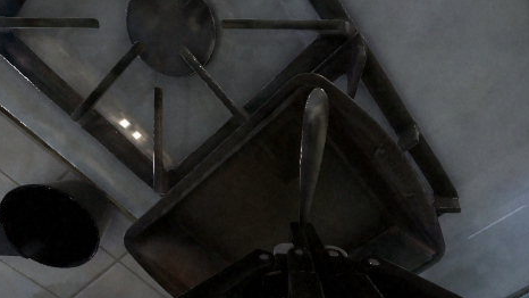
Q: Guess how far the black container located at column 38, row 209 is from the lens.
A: 26.4cm.
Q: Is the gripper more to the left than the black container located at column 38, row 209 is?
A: No.
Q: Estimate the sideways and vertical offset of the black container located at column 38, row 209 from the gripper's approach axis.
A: Left 27.0cm, down 1.8cm.
